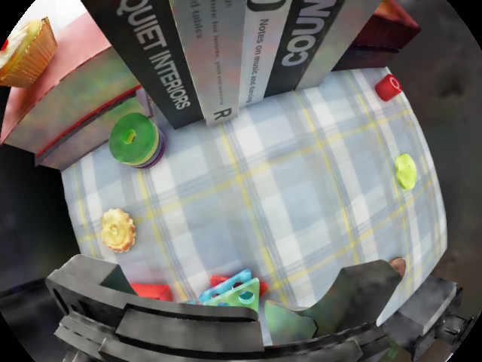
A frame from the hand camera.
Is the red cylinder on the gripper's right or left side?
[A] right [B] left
[A] right
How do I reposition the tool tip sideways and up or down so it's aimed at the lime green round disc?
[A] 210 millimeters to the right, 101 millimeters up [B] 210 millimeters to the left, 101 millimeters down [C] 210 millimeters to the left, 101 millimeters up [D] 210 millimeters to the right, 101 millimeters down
[A] 210 millimeters to the right, 101 millimeters up
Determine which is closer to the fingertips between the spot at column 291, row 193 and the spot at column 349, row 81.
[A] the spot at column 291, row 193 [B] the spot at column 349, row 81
[A] the spot at column 291, row 193
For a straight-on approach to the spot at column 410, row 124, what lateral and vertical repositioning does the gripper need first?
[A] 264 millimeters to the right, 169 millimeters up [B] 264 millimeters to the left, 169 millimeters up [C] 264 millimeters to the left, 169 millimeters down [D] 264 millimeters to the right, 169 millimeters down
[A] 264 millimeters to the right, 169 millimeters up
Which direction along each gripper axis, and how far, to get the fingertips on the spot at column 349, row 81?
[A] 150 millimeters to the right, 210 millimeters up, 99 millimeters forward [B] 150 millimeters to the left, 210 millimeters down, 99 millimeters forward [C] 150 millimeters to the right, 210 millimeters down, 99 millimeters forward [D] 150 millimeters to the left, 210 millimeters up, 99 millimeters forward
[A] 150 millimeters to the right, 210 millimeters up, 99 millimeters forward
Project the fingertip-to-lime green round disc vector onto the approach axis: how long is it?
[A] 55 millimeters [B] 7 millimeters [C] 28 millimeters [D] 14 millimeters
[A] 55 millimeters
